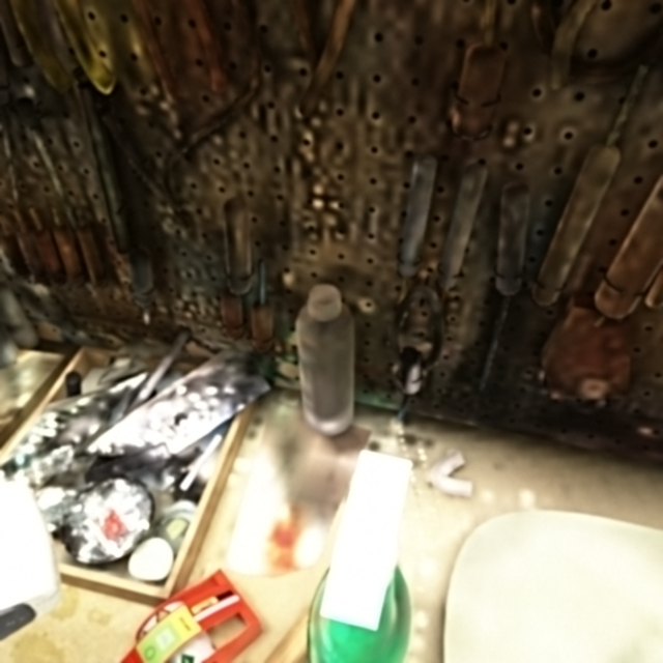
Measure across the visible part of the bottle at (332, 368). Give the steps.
Physical size: about 5.0 cm
Edge pixels: (300, 368), (353, 368)
Apparent size = 353 - 300 = 53 px
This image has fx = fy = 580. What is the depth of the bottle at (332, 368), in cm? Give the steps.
Depth = focal length * physical size / apparent size = 580 * 5.0 / 53 = 54.7 cm
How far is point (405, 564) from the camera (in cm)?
50.5
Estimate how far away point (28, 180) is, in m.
0.527
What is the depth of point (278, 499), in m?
0.549
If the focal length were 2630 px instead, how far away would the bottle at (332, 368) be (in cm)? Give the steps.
Depth = focal length * physical size / apparent size = 2630 * 5.0 / 53 = 248.1 cm
